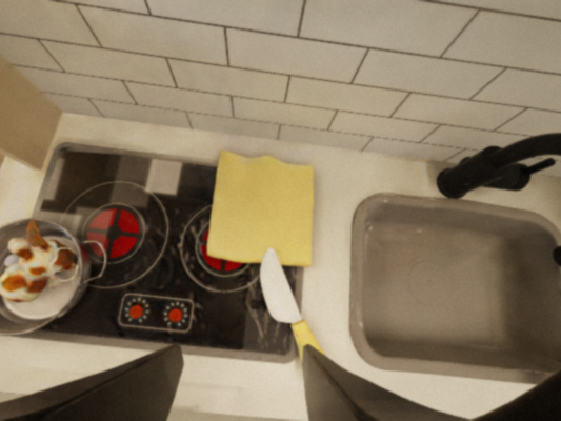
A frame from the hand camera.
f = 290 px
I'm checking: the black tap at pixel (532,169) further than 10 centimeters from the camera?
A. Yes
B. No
A. Yes
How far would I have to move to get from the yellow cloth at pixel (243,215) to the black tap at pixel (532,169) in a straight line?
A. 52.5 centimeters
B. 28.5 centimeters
B. 28.5 centimeters
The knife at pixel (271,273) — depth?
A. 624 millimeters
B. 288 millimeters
B. 288 millimeters
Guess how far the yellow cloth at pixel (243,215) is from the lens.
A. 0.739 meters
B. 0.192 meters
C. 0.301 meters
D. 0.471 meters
C. 0.301 meters
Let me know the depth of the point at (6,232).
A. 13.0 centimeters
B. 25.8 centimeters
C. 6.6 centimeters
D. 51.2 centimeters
B. 25.8 centimeters
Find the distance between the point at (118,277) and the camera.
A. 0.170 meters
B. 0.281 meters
B. 0.281 meters
